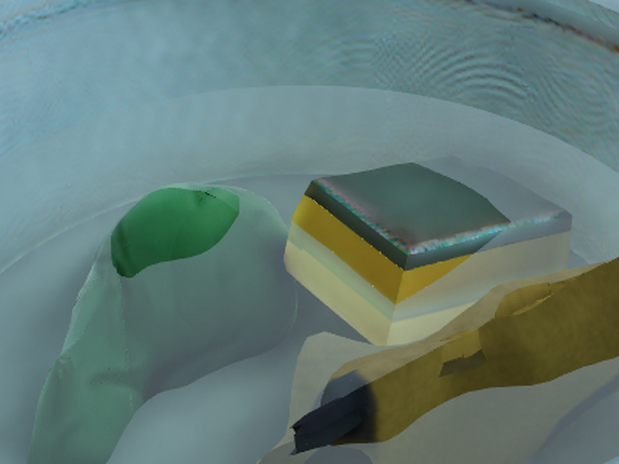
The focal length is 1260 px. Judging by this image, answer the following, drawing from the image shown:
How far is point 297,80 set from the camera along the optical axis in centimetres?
56.1

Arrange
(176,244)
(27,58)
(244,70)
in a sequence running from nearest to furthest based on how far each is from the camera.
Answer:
1. (176,244)
2. (27,58)
3. (244,70)

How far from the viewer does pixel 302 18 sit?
549 mm

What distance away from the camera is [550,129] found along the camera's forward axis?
0.523m

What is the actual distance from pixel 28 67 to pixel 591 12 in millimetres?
226

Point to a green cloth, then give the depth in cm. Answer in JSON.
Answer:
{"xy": [142, 238], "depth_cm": 46.4}

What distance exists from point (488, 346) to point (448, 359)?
0.014 metres

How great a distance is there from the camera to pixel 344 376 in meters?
0.397

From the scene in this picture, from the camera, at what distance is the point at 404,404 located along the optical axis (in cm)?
38.5

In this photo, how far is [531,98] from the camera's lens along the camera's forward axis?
1.722 feet

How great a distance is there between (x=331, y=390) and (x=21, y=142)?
0.659ft

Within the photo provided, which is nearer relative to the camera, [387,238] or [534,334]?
[534,334]

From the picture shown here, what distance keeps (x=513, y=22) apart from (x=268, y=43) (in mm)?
107

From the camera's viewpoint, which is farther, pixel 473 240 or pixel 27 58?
pixel 27 58

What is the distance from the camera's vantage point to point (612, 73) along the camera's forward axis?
49.3 cm

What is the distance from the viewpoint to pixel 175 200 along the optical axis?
48.0 cm

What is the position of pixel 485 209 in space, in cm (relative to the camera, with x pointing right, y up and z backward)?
(6.7, 0.9, -47.9)

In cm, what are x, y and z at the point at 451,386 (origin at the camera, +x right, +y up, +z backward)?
(4.5, -4.9, -39.7)
